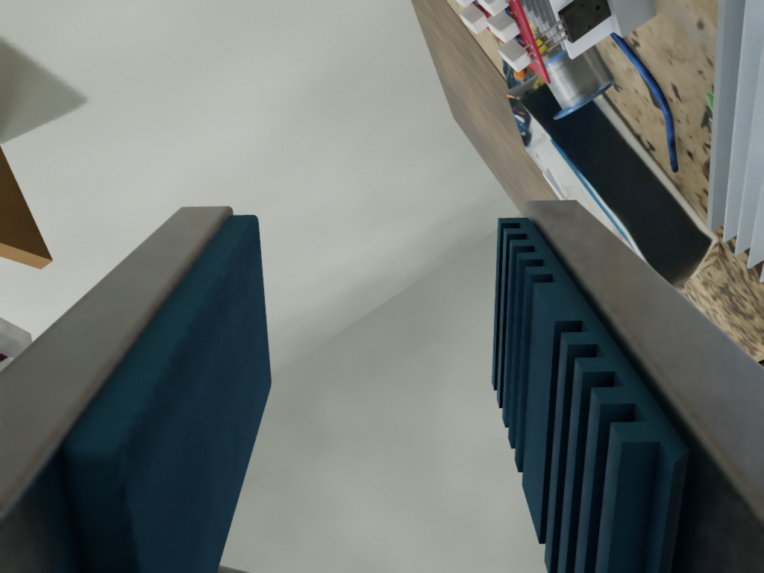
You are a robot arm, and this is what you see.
(1) In the gripper frame, how far must I translate up or down so I'm aligned with the point at <630, 31>? [m] Roughly is fine. Positive means up.
Solution: 0.02
(2) For alignment with the point at <566, 15>, is a left correction of the hand required? Return a boolean.
Solution: False
(3) Is the gripper going to be short of the point at <572, 27> even after moving 0.19 m in the direction it points? Return a boolean.
Solution: True
(4) Looking at the image, does the point at <630, 31> sit to the right of the end effector? Return a boolean.
Solution: True
(5) How far must I translate sideways so my jaws align with the point at <572, 27>? [m] Roughly is fine. Count right as positive.
Solution: 0.11
(6) For the hand to aim right at the point at <566, 15>, up or down according to its camera?
Solution: up
